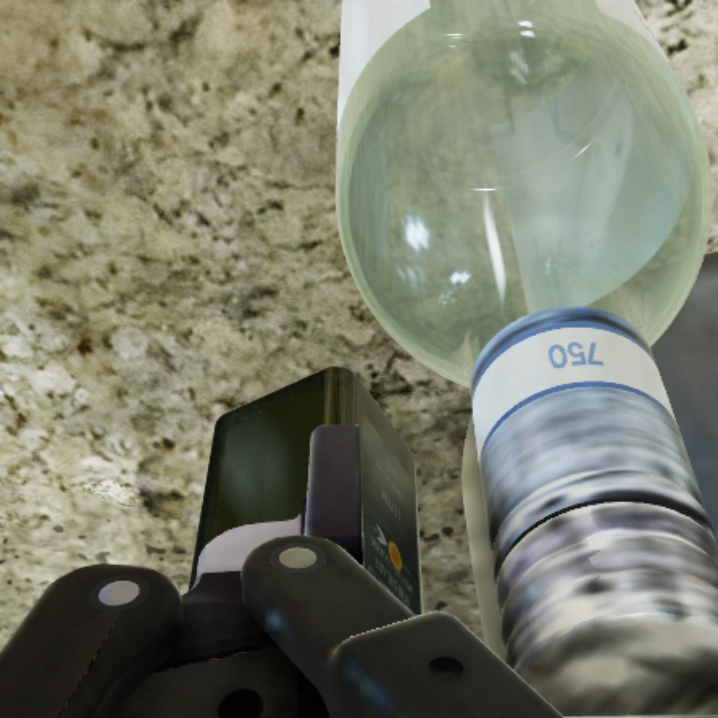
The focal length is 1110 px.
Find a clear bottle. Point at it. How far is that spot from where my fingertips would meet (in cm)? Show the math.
Where the fingertips would meet: at (567, 462), depth: about 16.9 cm
Clear bottle: at (467, 108), depth: about 19.1 cm
Ahead = object depth - fingertip depth = 19.1 - 16.9 = 2.2 cm
Right of the fingertips: about -1.4 cm
Down from the fingertips: about -5.9 cm
Total distance = sqrt(ahead^2 + right^2 + down^2) = sqrt(2.2^2 + (-1.4)^2 + (-5.9)^2) = 6.5 cm
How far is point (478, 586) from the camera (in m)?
0.448
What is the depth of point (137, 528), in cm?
54.5
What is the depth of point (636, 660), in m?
0.126
